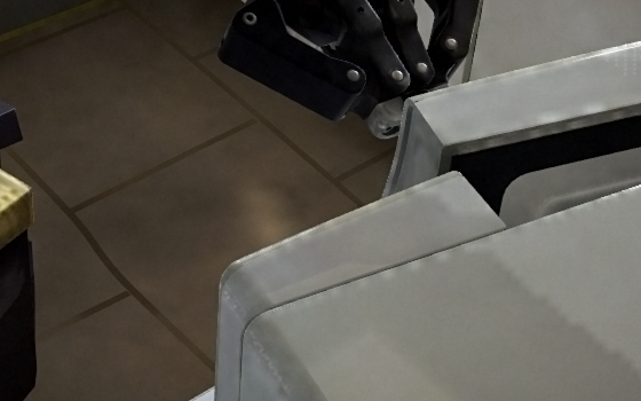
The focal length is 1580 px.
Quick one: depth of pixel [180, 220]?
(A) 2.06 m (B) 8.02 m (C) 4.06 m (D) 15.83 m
(A) 2.06 m
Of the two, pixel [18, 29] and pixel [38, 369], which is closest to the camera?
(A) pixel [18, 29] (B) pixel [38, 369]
(B) pixel [38, 369]
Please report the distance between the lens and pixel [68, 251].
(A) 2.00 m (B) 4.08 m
(A) 2.00 m
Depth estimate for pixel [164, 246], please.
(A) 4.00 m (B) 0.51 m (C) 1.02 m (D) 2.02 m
(D) 2.02 m
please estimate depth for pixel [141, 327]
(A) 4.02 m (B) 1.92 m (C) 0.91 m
(B) 1.92 m
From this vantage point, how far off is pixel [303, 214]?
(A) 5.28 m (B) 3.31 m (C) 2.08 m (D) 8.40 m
(C) 2.08 m
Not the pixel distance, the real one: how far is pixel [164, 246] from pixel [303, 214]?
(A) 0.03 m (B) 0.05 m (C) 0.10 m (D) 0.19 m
(D) 0.19 m
